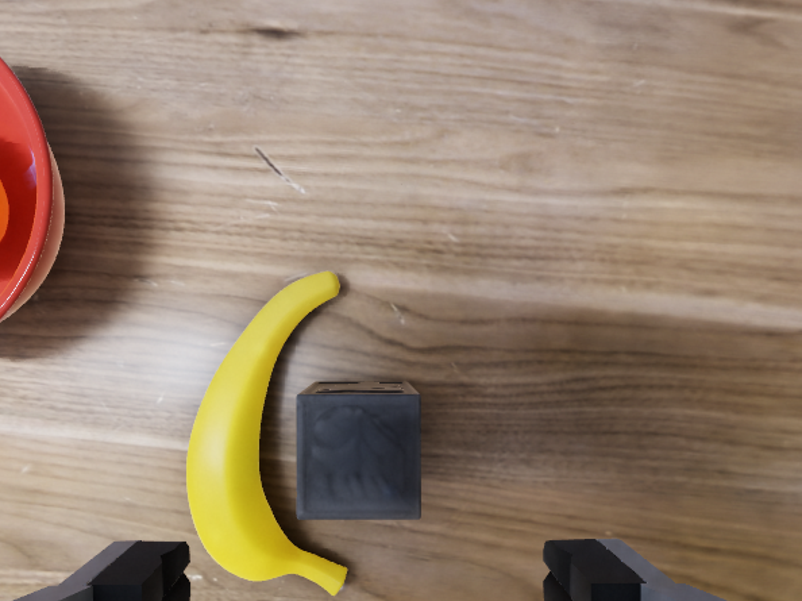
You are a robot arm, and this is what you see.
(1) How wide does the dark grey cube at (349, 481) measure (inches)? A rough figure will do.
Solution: Around 2 in
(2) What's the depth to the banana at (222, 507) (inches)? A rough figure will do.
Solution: Around 7 in
